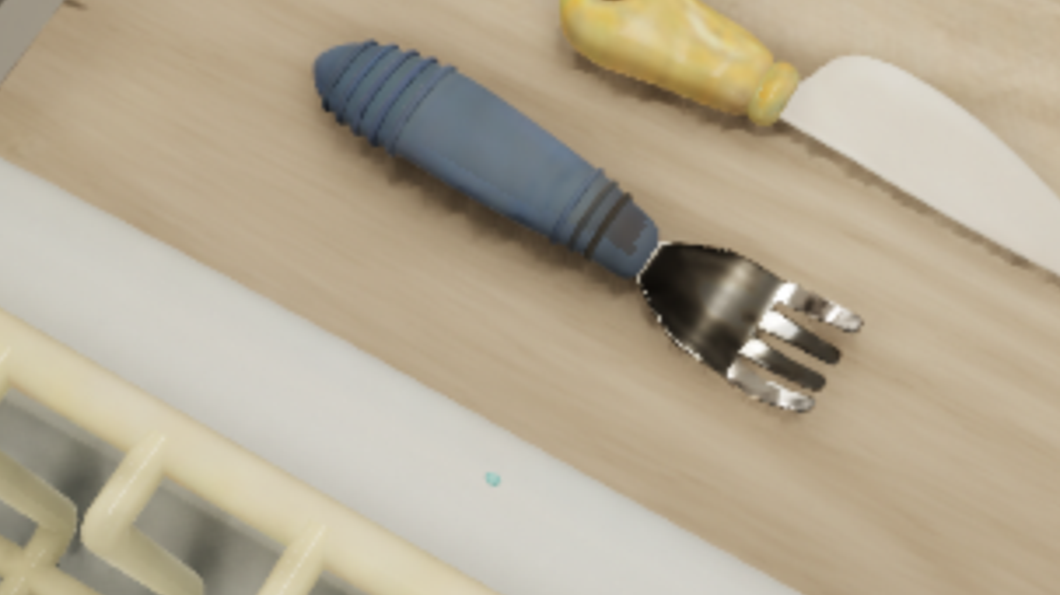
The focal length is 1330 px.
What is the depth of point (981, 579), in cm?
26.4
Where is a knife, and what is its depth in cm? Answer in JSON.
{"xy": [953, 176], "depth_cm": 29.3}
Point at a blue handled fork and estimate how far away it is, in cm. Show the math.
Pixel: (453, 134)
Opposite edges: (318, 56), (770, 335)
Size in the image = √((770 - 318)² + (335 - 56)²) = 531 px
True size ≈ 11.5 cm
Distance from the camera = focal length × true size / size in the image = 1330 × 11.5 / 531 = 28.8 cm
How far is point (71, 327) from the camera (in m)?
0.188
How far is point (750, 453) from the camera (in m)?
0.272
